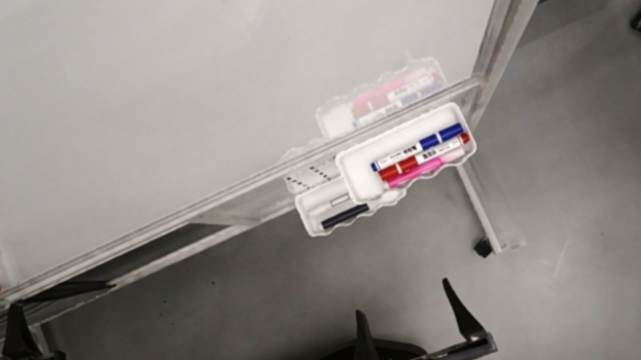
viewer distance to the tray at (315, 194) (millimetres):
1132
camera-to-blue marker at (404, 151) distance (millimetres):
884
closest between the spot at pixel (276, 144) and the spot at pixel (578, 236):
spot at pixel (276, 144)
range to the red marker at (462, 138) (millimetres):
873
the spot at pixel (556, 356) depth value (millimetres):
1440
